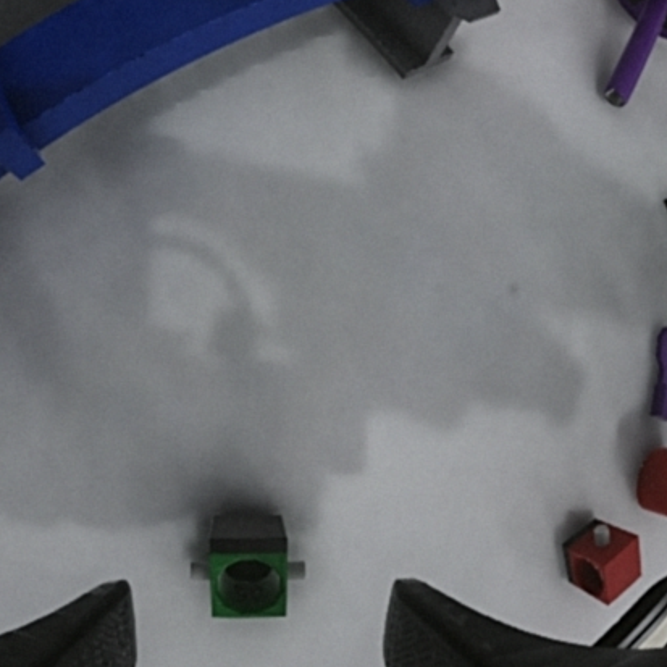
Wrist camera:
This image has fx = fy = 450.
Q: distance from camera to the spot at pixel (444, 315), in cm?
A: approximately 15.2 centimeters
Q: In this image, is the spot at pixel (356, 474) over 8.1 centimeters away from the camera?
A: yes
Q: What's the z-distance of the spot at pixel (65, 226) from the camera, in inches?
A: approximately 5.0 inches
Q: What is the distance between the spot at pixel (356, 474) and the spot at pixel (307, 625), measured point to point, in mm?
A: approximately 59 millimeters
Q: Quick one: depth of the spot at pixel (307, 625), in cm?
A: approximately 13.6 centimeters
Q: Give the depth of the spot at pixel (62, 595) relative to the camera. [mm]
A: approximately 119 millimeters
